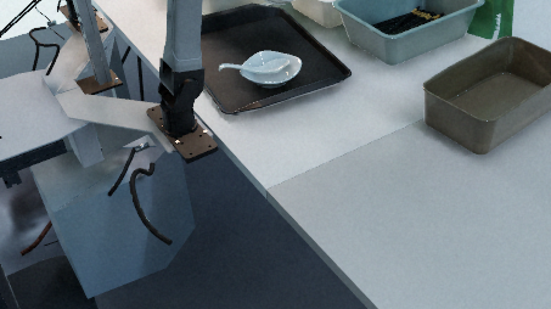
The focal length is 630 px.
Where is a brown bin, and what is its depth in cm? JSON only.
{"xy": [492, 93], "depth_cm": 132.8}
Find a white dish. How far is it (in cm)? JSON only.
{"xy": [277, 77], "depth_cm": 138.7}
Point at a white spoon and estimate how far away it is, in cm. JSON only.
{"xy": [281, 62], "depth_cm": 141.0}
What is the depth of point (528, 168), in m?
1.14
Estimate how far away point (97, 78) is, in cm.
140.4
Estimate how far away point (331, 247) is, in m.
1.01
